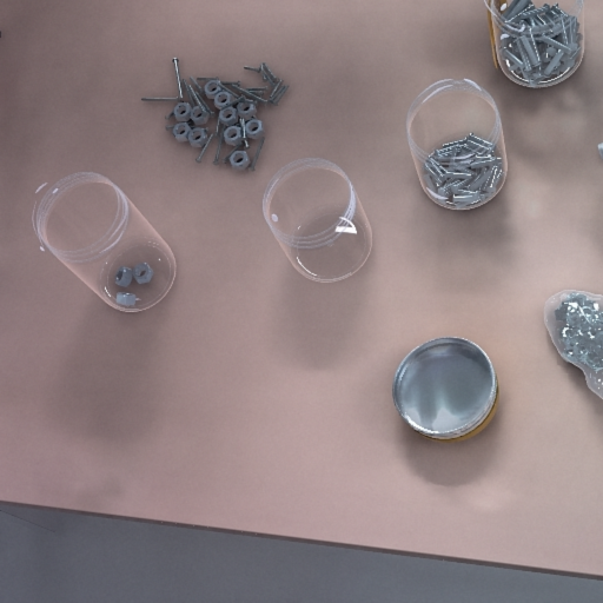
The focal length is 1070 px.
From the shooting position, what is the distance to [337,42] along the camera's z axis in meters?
1.094

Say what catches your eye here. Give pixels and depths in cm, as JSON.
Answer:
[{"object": "clear plastic jar", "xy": [304, 212], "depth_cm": 101.7}, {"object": "round metal container", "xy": [424, 390], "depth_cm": 90.0}]

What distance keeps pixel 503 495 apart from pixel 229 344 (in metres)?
0.287

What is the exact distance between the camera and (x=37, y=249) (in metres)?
1.090

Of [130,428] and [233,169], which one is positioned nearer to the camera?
[130,428]

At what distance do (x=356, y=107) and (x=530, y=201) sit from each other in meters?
0.204

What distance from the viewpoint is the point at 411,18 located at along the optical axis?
3.552ft

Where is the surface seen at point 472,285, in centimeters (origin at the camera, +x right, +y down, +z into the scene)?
(15.4, -1.4, 95.6)

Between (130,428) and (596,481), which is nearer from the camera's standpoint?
(596,481)

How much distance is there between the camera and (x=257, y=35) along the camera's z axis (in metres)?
1.123

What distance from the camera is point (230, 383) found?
38.55 inches

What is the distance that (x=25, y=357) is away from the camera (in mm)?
1044

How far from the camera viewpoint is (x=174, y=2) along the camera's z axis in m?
1.168

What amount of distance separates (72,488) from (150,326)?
16.7cm

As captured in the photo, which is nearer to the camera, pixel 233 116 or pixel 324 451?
pixel 324 451

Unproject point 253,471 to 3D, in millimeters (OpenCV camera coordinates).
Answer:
(-42, 150, 941)

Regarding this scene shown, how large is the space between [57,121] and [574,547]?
0.685 metres

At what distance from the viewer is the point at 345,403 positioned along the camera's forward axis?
37.17 inches
